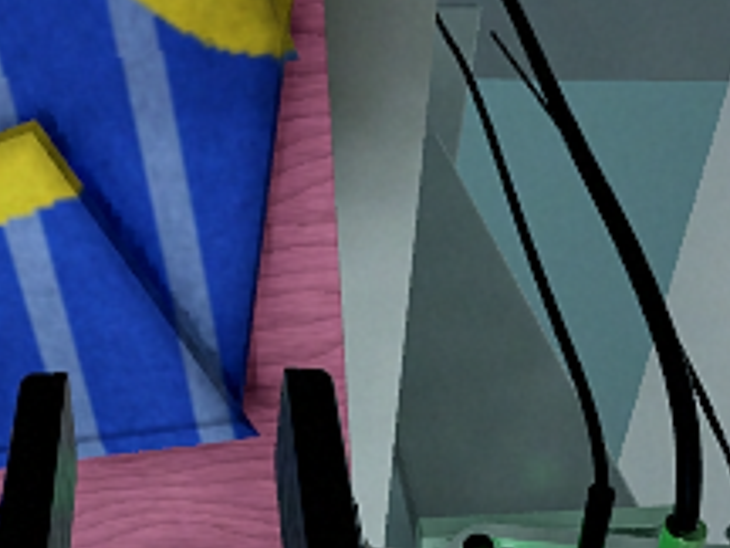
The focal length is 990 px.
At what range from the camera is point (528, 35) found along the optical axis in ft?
2.133

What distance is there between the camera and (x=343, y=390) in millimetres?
202

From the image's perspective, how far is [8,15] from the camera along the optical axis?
152 millimetres

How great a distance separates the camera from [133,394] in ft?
0.605

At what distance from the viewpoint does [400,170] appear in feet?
0.989

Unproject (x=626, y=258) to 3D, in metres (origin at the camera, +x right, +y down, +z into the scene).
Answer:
(0.110, -0.006, 0.461)

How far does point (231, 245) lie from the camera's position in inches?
6.97

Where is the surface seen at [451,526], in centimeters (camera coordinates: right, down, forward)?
(4.2, 13.2, 52.9)

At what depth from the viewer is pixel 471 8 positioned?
1.030 m

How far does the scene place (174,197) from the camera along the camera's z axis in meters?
0.171

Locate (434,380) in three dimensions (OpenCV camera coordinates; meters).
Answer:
(0.042, 0.071, 0.677)

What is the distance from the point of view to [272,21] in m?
0.159
